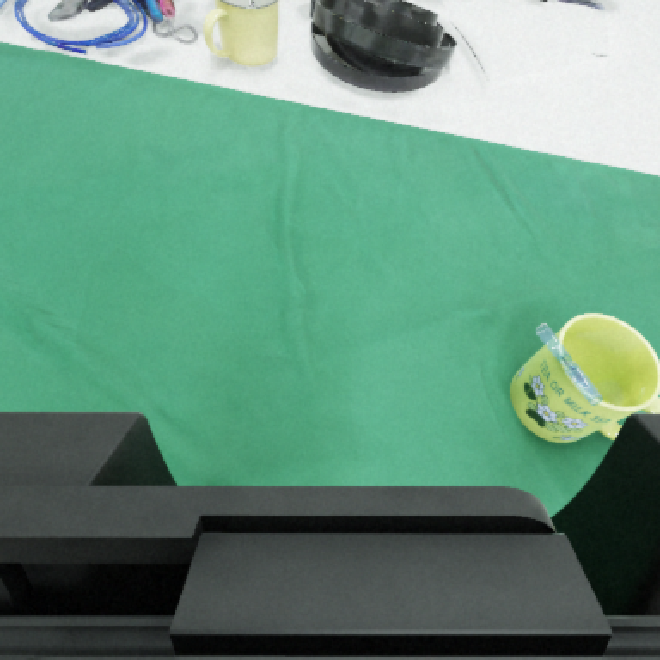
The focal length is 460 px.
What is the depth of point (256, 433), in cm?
40.2
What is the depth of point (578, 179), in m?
0.619
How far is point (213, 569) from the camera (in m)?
0.034
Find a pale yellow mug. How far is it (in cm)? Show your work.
Location: (234, 18)
Opposite edges: (203, 33), (278, 33)
Span in pixels = 278 - 203 = 75 px
True span ≈ 10.7 cm
Depth = focal length * true span / span in pixels = 460 * 10.7 / 75 = 65.6 cm
